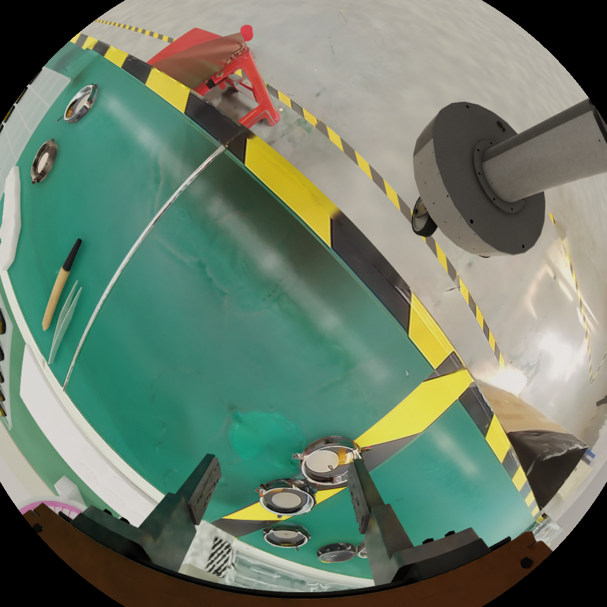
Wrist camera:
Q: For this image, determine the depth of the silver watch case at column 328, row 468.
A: 156 mm or so.
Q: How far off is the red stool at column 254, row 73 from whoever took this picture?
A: Maybe 480 mm.
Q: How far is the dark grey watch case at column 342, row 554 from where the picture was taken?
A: Depth: 170 mm.
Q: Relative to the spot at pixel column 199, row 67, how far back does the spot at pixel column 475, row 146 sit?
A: 117 mm behind.
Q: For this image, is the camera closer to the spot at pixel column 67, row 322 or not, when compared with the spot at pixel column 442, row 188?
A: yes
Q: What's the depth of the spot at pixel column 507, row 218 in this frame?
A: 531 mm, roughly.
